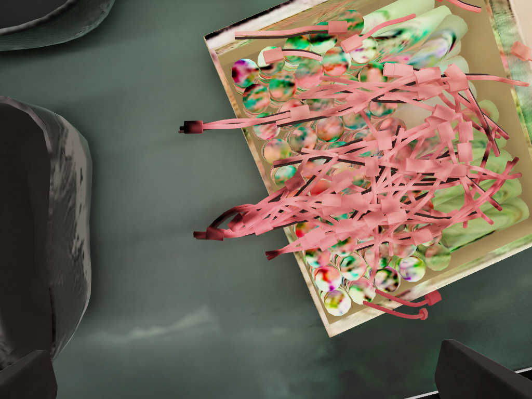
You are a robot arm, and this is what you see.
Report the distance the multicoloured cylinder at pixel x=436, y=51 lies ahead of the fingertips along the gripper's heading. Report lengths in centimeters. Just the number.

13.7

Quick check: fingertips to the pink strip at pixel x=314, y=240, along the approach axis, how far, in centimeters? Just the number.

8.7

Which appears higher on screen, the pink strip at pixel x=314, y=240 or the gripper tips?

the pink strip at pixel x=314, y=240

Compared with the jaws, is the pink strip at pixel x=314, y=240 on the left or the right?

right

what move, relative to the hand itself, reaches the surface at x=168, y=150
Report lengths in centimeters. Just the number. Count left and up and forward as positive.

4.7, 1.0, 16.6

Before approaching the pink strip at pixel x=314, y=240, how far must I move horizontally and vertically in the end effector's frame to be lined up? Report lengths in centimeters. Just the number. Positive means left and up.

-3.1, -1.2

